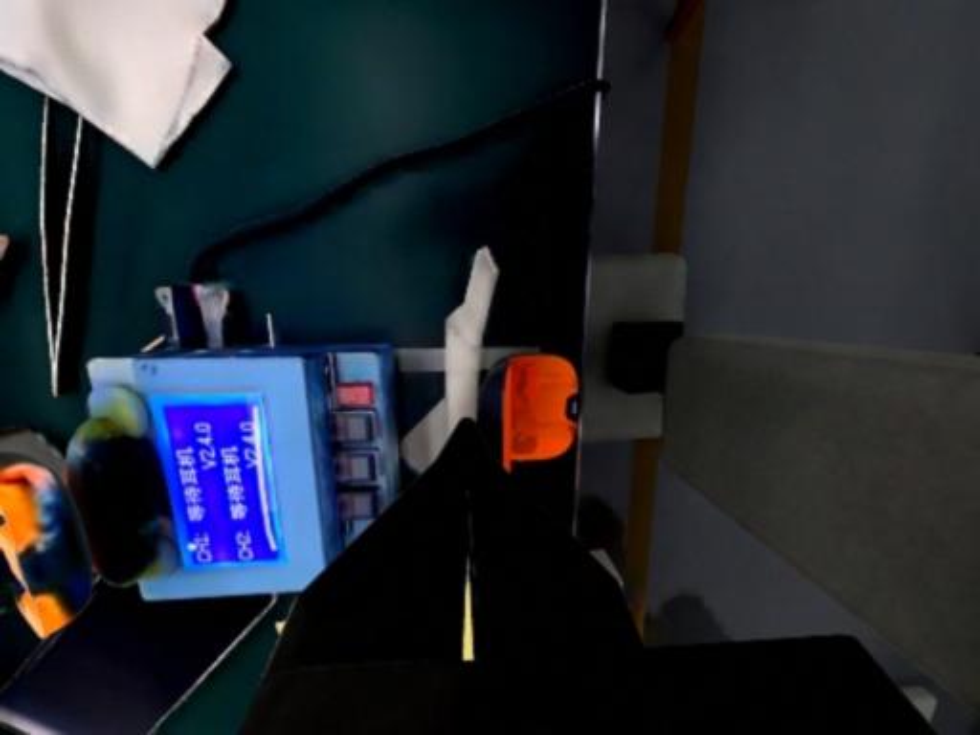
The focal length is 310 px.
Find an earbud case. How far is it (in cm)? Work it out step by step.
Location: (529, 410)
Edges: (527, 354), (527, 461)
Size in the image = 461 - 354 = 107 px
Physical size ~ 5.7 cm
Depth = focal length * physical size / size in the image = 310 * 5.7 / 107 = 16.5 cm
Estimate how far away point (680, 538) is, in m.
1.109
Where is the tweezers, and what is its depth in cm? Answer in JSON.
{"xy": [62, 272], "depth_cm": 14.5}
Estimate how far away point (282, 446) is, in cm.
12.6
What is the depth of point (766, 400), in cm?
24.6
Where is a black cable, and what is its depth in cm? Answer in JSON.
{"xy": [538, 108], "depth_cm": 14.4}
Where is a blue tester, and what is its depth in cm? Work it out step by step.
Location: (303, 479)
Edges: (161, 287), (217, 597)
Size in the image = sqrt((217 - 161)**2 + (597 - 287)**2) = 315 px
Physical size ~ 13.7 cm
Depth = focal length * physical size / size in the image = 310 * 13.7 / 315 = 13.5 cm
